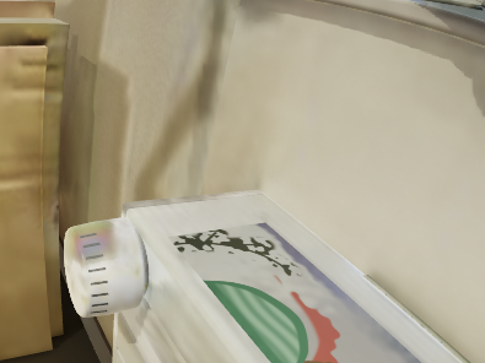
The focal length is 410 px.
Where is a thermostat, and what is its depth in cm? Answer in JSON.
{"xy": [106, 270], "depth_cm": 22.6}
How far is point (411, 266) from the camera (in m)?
0.229
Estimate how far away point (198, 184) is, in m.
0.431
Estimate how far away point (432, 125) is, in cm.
20.5
